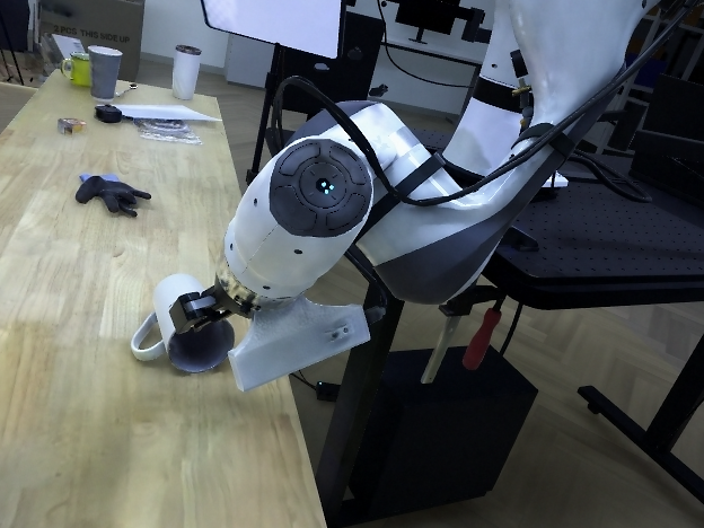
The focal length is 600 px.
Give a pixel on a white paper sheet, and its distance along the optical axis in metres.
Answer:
(179, 111), 1.715 metres

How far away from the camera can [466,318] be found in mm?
2544

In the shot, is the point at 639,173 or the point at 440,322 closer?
the point at 639,173

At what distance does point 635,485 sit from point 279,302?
68.78 inches

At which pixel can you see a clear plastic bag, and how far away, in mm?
(157, 131), 1520 mm

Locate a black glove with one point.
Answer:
(107, 184)

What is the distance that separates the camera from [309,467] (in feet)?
2.11

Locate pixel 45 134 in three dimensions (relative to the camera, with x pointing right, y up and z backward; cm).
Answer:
(-69.8, 29.4, -132.7)

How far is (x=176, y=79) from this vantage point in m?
1.88

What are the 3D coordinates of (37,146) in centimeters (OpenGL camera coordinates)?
(-67.8, 25.4, -125.6)

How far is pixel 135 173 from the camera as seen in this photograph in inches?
49.57

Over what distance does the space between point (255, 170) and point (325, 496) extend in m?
0.84

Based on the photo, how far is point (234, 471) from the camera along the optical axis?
24.07 inches

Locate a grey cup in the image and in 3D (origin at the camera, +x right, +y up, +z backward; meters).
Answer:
(105,84), at (-0.692, 0.505, -1.642)

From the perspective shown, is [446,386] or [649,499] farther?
[649,499]

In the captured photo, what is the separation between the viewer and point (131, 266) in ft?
3.00

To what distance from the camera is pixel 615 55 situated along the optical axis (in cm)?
46.6

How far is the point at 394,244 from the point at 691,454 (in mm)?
2068

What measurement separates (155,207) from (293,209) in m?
0.82

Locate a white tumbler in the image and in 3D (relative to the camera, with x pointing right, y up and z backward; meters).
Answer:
(183, 76), at (-0.536, 0.596, -1.869)

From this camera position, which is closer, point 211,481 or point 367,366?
point 211,481

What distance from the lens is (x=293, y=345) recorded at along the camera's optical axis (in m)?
0.53
